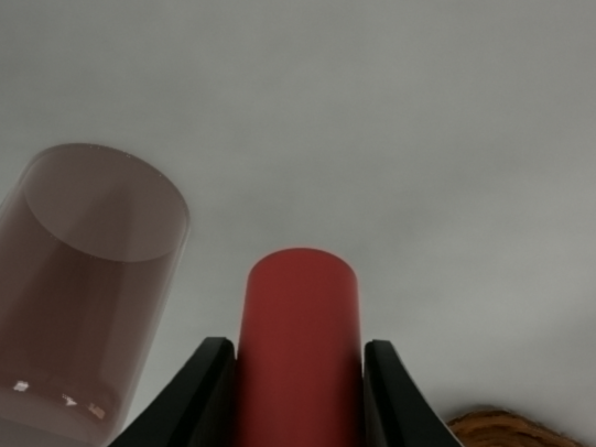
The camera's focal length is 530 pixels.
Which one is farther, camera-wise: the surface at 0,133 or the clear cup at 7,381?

The surface at 0,133

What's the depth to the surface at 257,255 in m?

About 0.235 m

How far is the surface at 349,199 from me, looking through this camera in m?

About 0.209 m

